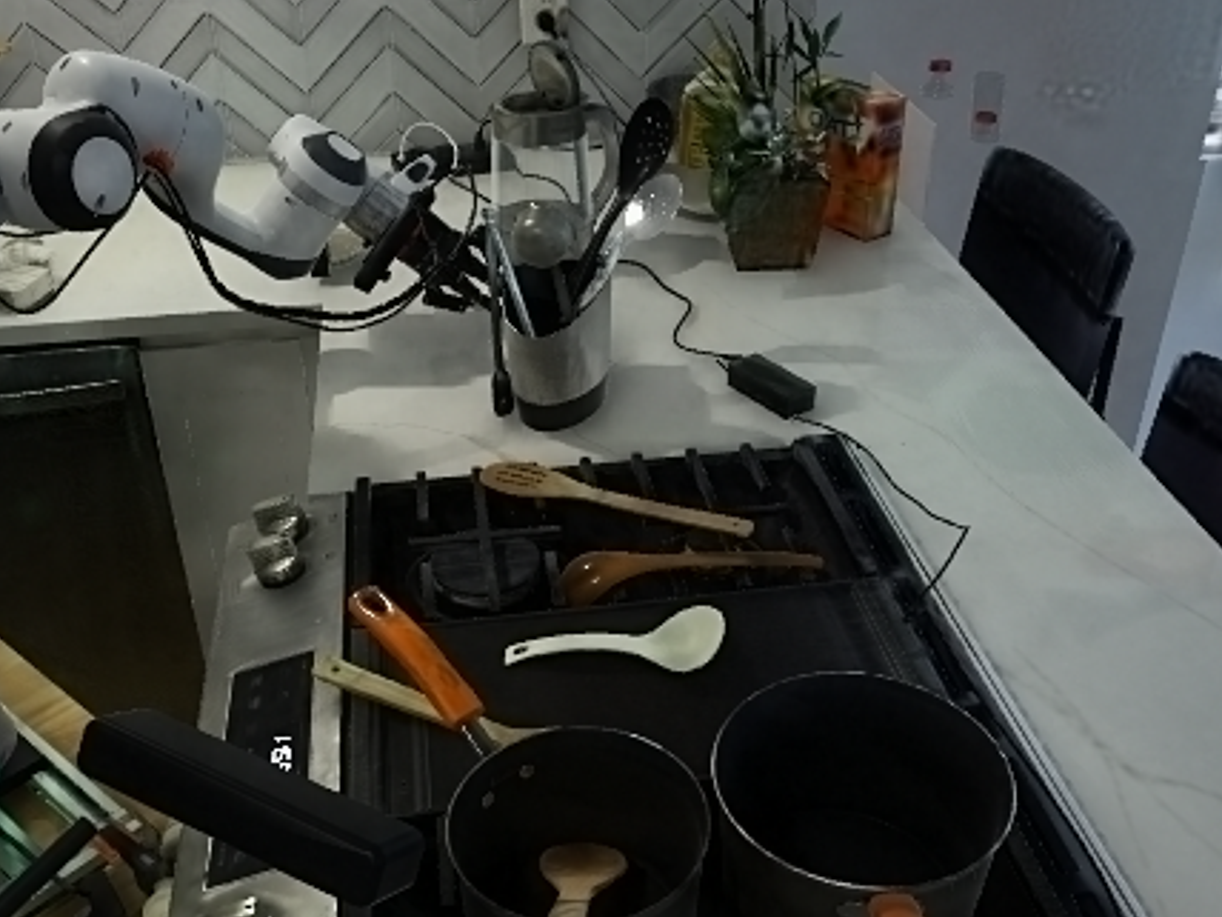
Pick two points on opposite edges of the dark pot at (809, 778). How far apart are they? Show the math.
Real size ≈ 16.1 cm
Opposite edges: (722, 866), (978, 897)
Apparent size = √((978 − 722)² + (897 − 866)²) = 258 px
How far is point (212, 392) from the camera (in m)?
1.89
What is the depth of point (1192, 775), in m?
1.04
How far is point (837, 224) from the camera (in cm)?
200.8
